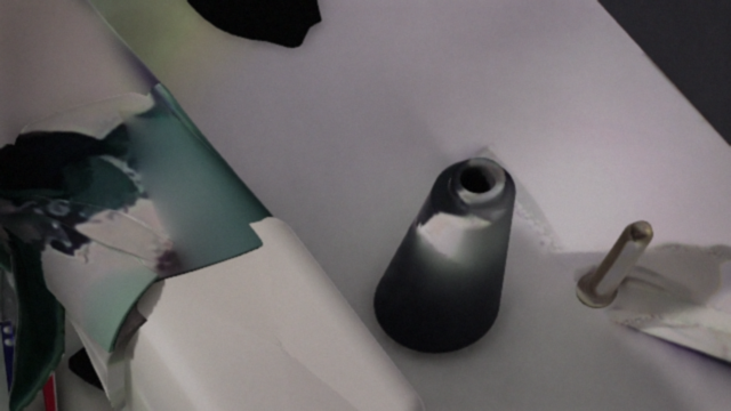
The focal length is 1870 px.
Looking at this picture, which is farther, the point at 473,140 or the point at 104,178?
the point at 473,140

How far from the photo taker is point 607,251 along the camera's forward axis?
1.062m

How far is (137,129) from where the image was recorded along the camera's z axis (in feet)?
2.711

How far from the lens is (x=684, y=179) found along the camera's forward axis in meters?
1.088

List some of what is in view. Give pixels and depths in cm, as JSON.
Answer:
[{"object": "dark green cloth", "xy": [94, 163], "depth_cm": 81.3}, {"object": "thread stand rod", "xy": [601, 296], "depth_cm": 104.1}]

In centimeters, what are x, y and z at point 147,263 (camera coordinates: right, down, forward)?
(-9.2, 2.5, 79.3)

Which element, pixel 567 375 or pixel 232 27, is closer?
pixel 567 375

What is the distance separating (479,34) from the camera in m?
1.121

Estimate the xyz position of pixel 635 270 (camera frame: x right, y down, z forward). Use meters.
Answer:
(0.153, 0.037, 1.059)

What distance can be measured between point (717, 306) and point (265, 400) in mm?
370

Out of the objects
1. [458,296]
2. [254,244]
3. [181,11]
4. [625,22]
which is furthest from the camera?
[625,22]

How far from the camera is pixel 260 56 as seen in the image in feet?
3.613

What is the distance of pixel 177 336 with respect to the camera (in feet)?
2.572

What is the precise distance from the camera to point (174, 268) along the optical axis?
31.22 inches

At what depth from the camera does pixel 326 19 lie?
3.663 feet

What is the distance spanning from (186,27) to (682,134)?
30.0 cm

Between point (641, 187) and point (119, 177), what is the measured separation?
0.382m

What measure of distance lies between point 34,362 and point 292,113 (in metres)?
0.299
